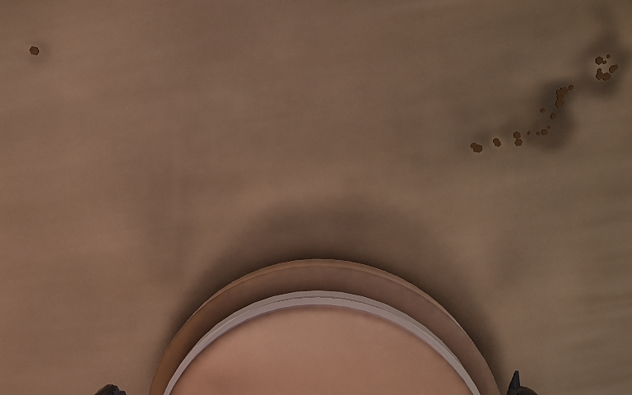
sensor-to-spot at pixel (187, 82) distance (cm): 11.1
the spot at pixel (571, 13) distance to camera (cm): 10.5
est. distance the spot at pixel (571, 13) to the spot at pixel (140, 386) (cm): 16.5
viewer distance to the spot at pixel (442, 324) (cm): 10.4
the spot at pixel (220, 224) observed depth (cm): 11.4
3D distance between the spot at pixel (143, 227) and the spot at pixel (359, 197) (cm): 6.5
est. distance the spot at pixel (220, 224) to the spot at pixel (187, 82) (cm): 4.2
